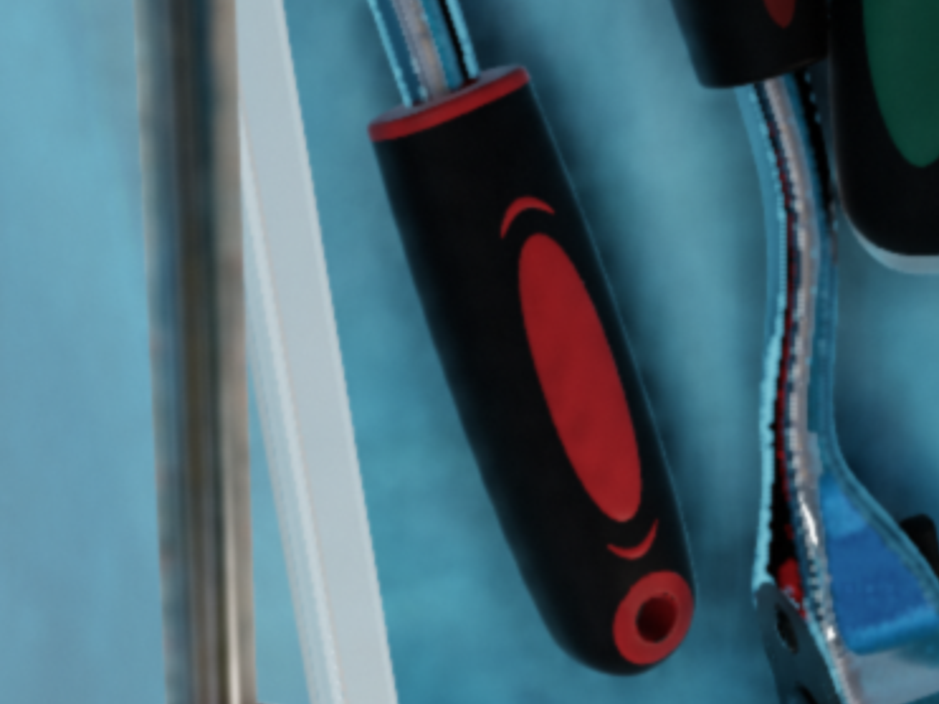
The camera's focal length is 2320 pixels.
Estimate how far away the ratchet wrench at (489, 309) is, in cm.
24.9
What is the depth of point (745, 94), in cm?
23.2
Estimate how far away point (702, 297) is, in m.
0.257
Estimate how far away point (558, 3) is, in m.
0.249
